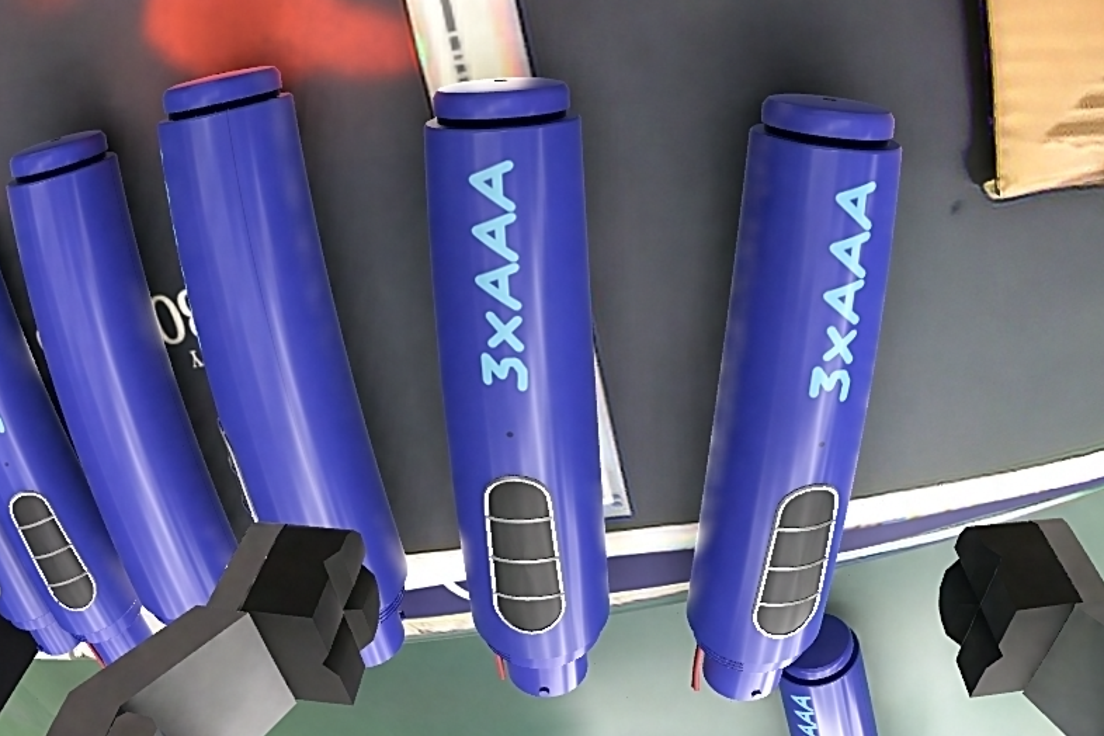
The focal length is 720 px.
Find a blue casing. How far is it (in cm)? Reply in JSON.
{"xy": [502, 367], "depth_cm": 14.6}
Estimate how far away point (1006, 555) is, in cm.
7.9
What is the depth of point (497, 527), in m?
0.165
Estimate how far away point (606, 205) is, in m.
0.167
